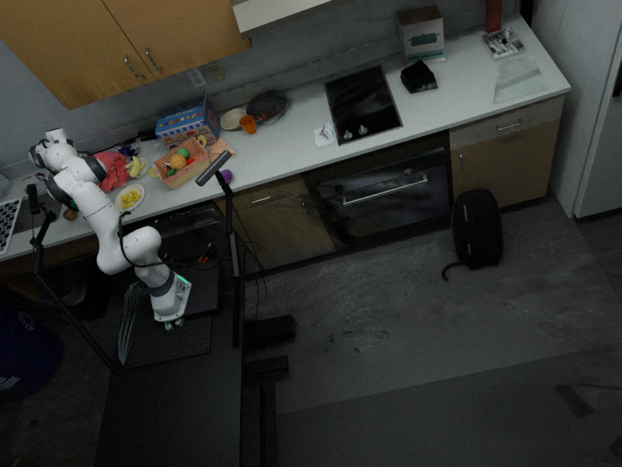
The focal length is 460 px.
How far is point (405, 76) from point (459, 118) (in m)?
0.354

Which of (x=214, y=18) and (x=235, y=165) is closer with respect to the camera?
(x=214, y=18)

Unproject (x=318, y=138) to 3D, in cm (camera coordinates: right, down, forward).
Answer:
(3.7, -46.6, 227.7)

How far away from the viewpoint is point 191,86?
249.5 cm

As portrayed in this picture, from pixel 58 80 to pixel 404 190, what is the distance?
169.3cm

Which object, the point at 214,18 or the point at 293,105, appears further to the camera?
the point at 293,105

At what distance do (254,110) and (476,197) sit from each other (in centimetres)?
126.3

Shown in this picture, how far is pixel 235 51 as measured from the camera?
78.49 inches

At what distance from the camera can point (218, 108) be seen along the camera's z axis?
2618mm

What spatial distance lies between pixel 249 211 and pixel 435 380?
128.4 centimetres

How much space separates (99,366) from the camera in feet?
9.798

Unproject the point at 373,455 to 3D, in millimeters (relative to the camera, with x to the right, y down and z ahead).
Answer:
(301, 1073, 2244)

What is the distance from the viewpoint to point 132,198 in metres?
2.418

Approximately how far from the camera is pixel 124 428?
1.822 metres

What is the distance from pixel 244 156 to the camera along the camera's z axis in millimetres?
2364

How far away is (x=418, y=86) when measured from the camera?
7.252 ft
